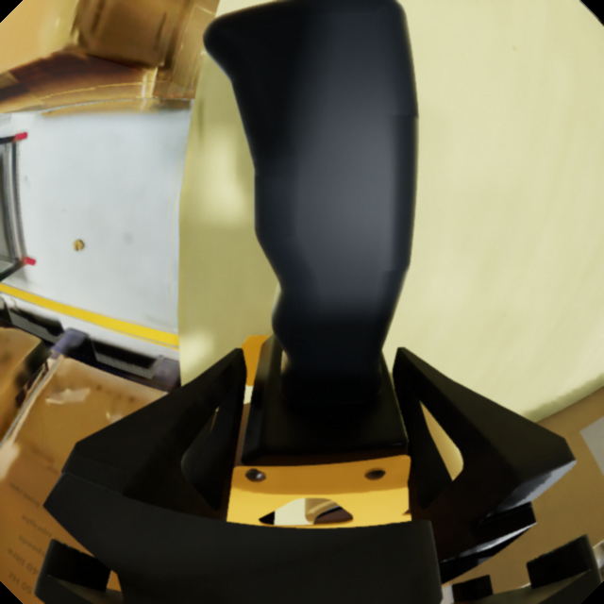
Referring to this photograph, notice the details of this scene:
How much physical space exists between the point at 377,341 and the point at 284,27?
0.250 feet

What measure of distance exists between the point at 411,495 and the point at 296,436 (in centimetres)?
5.0

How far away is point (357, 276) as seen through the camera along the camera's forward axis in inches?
2.47

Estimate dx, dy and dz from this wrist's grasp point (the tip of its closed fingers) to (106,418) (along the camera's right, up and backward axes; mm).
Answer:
(-559, -304, -505)

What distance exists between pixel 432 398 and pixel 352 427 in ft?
0.084

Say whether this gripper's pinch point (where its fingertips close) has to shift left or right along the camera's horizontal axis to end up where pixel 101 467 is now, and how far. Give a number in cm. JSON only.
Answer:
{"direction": "left", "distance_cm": 4.5}

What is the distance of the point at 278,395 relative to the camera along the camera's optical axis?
93mm

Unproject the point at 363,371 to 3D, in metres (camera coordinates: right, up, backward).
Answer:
(0.018, -0.020, -0.079)

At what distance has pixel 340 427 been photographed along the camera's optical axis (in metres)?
0.080

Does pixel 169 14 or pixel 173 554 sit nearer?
pixel 173 554

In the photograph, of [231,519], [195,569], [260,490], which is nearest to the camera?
[195,569]

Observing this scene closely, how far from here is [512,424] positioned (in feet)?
0.155

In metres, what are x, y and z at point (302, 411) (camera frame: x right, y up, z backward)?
(0.000, -0.035, -0.087)

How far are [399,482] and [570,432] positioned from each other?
0.250 metres

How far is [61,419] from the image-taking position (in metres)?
0.551

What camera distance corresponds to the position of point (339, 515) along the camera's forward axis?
0.117 metres

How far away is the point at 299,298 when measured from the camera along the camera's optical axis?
67 millimetres

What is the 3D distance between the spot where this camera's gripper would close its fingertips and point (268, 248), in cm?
6.4

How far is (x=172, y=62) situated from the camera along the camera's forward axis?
0.967ft

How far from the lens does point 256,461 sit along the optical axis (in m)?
0.078

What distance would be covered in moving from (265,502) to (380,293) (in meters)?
0.097

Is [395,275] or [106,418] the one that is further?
[106,418]

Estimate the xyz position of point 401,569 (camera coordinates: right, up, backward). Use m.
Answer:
(0.014, -0.037, -0.025)

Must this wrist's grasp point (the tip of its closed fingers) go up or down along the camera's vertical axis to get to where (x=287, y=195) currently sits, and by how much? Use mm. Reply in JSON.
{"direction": "up", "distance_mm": 45}

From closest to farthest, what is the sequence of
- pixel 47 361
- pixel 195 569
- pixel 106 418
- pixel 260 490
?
pixel 195 569 → pixel 260 490 → pixel 106 418 → pixel 47 361

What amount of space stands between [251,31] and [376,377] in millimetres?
93

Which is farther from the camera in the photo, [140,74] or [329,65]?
[140,74]
